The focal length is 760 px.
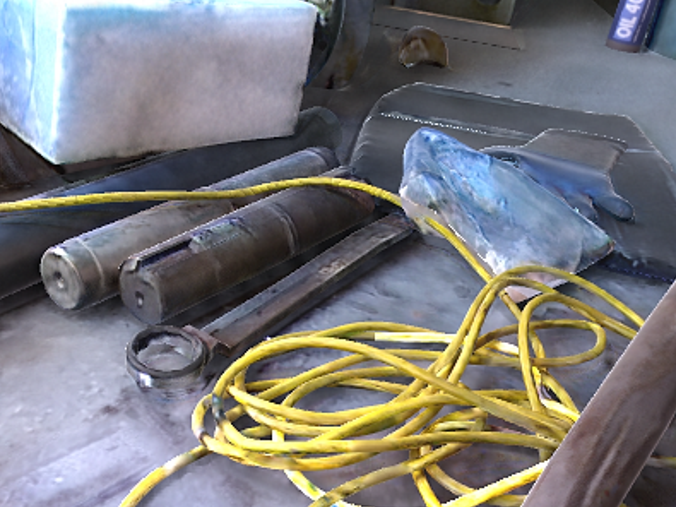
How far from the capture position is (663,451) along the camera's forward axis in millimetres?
451

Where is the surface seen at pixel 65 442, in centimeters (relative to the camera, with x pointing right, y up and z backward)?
(-13.9, -9.6, -37.2)

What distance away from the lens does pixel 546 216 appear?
23.91 inches

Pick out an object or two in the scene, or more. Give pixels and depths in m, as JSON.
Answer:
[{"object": "yellow extension cord", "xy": [553, 423], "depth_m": 0.410}, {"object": "dark steel shaft", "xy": [219, 242], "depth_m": 0.493}, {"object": "steel ring spanner", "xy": [343, 257], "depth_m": 0.570}, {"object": "white block", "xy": [65, 98], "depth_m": 0.517}]

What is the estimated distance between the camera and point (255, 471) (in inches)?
14.90

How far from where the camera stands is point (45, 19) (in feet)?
1.672

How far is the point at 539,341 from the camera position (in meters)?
0.525

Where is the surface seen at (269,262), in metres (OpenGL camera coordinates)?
(-0.049, -0.007, -0.535)

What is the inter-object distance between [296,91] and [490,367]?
1.004ft

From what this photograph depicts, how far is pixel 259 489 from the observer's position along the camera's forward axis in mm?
369

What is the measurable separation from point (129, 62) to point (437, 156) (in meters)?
0.247

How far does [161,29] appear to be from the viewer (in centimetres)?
54.9

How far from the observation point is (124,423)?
0.392 metres
